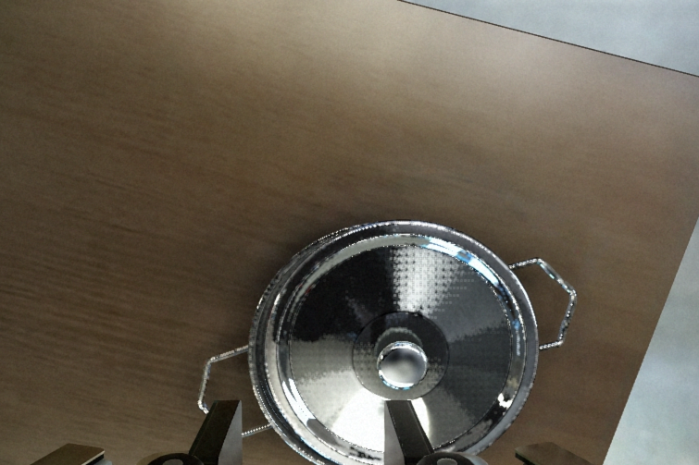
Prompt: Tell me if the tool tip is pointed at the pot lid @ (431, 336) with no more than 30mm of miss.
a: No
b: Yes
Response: a

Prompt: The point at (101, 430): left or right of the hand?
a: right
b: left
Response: b

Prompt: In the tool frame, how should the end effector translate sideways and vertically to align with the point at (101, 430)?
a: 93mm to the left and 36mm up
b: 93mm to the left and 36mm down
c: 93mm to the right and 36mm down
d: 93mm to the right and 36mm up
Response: b

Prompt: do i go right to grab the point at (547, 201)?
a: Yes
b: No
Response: a

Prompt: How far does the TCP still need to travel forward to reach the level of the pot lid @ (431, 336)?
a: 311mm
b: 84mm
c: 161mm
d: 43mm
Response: d

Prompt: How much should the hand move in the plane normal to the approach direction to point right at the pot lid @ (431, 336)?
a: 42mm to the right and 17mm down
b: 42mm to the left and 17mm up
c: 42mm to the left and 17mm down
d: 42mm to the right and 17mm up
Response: d

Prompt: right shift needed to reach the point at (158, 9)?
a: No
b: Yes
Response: a

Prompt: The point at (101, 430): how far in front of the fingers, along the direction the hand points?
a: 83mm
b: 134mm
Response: a

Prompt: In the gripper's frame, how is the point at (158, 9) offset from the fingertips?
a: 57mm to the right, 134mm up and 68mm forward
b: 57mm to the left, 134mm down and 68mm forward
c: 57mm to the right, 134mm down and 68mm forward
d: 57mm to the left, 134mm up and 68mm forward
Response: d

